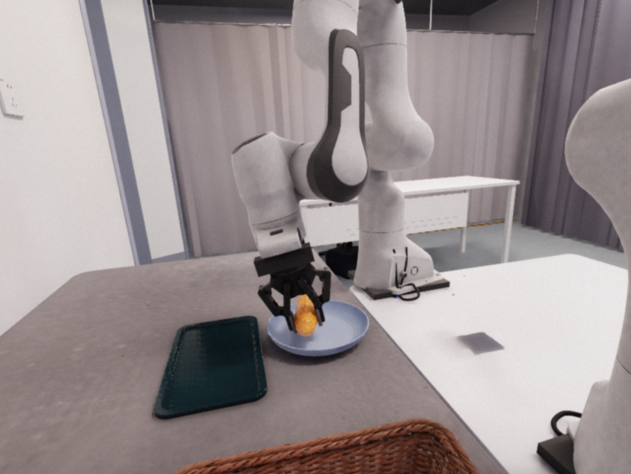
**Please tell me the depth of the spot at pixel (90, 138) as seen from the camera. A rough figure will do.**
140cm or so.

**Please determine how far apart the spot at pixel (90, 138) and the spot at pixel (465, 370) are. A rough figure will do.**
Close to 154cm.

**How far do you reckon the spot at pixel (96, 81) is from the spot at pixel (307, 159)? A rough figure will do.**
149cm or so.

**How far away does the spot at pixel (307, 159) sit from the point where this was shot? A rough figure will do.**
53cm.

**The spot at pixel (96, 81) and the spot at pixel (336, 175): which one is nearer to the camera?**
Going with the spot at pixel (336, 175).

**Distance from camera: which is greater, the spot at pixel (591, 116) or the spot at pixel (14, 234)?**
I think the spot at pixel (14, 234).

